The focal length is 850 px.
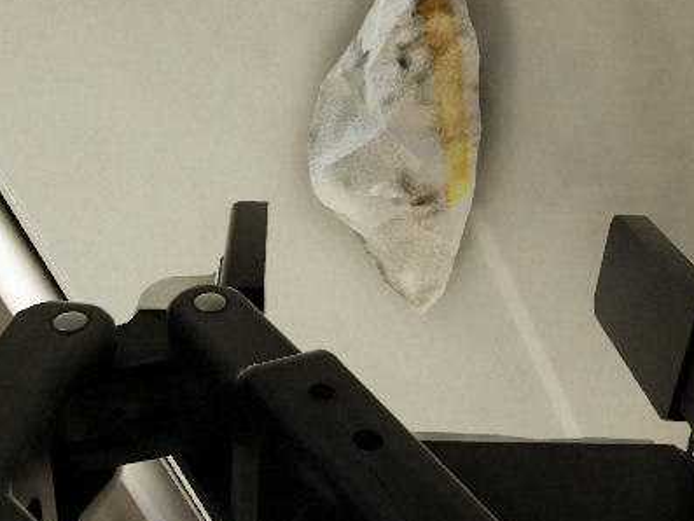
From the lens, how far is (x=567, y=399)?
9.76 inches

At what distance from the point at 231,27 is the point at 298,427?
14.4 cm

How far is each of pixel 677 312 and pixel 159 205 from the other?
132 mm

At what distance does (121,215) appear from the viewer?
220 millimetres

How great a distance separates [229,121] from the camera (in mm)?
215

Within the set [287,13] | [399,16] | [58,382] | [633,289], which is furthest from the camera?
[287,13]

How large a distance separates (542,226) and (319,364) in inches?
5.76

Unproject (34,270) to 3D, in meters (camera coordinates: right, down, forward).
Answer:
(-0.104, 0.003, 0.277)

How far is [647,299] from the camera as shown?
0.149 m

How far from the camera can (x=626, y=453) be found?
0.326 feet

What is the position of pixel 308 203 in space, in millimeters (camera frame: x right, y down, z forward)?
(-10, -15, 224)

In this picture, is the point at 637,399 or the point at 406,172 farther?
the point at 637,399

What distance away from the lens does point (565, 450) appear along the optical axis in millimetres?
99

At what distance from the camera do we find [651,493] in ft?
0.305

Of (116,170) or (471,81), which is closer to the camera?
(471,81)

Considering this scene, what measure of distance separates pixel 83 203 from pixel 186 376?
11.9cm

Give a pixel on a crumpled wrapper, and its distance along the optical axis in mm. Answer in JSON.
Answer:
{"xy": [387, 144], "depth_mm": 194}

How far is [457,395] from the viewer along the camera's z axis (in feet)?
0.803
